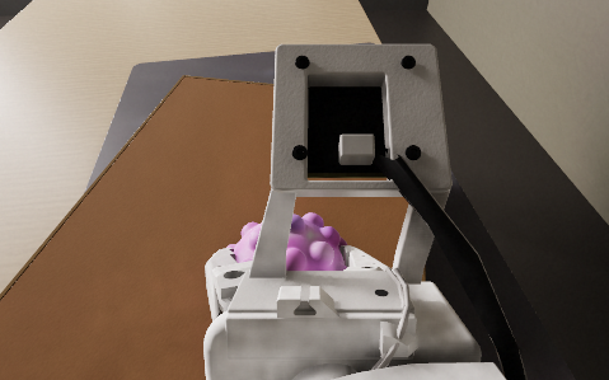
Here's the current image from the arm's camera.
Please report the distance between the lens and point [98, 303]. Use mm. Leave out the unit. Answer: 197
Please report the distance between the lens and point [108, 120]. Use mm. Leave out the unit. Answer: 469
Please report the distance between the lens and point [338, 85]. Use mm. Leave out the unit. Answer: 101
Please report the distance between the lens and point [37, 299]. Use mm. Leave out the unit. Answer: 200
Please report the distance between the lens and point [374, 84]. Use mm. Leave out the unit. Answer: 100
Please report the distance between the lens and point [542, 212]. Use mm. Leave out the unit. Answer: 1237
